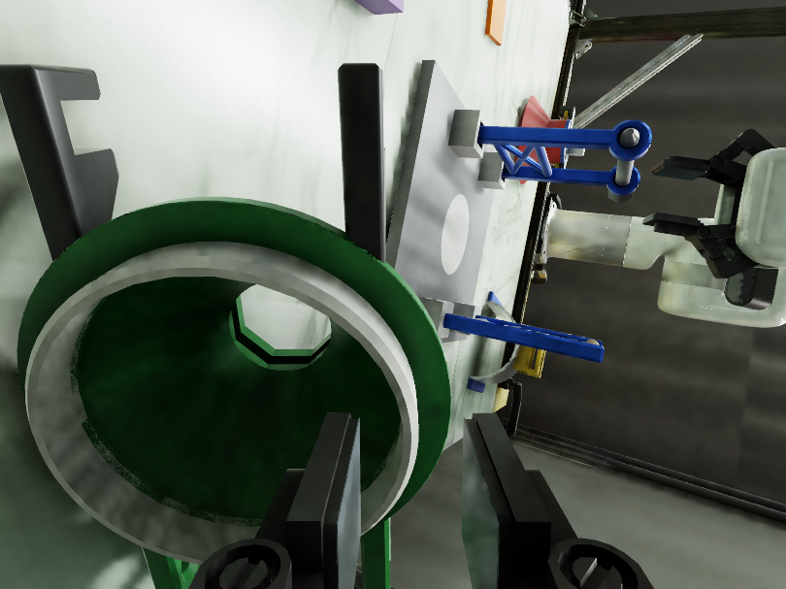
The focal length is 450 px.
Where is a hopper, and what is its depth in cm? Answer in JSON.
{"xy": [146, 353], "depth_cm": 14.9}
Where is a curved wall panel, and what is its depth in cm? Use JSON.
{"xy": [517, 363], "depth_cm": 61.0}
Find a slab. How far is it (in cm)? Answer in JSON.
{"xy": [446, 228], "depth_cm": 40.2}
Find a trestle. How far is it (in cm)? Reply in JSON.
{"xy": [533, 141], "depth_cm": 35.2}
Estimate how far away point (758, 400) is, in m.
1.067
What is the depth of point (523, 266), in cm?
84.9
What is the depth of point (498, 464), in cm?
7.9
